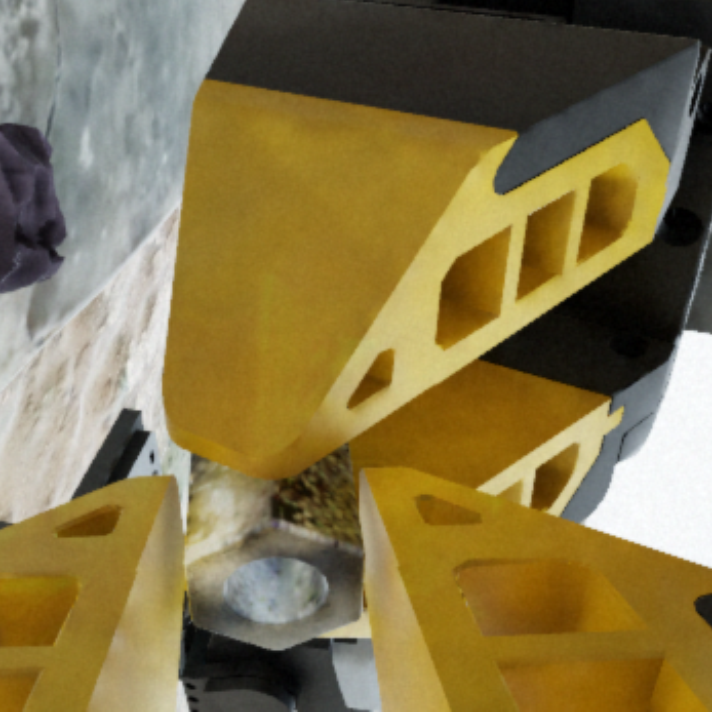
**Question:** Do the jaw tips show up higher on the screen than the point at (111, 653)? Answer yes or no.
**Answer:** Yes.

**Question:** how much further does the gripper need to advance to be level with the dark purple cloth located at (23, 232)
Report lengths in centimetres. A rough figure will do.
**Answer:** 27 cm.

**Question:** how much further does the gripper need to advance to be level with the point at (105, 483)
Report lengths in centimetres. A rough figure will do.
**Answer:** 29 cm.

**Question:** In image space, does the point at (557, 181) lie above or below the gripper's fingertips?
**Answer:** Above.

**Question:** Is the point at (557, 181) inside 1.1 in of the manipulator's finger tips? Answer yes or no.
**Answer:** No.

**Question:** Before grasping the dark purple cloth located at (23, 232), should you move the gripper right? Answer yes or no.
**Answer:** No.

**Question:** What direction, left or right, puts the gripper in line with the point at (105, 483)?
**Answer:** Left.

